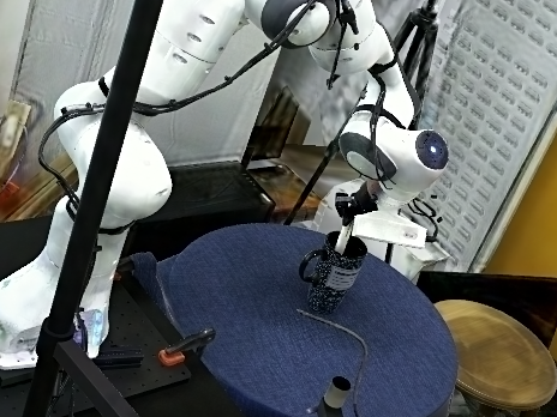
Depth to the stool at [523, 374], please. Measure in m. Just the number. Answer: 2.42
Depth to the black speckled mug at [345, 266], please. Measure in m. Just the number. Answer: 2.05
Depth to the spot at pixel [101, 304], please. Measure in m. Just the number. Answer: 1.64
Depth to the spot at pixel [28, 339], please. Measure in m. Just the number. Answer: 1.60
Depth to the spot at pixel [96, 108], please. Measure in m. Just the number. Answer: 1.48
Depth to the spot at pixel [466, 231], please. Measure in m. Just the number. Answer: 3.26
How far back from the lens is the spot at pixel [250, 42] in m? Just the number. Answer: 2.85
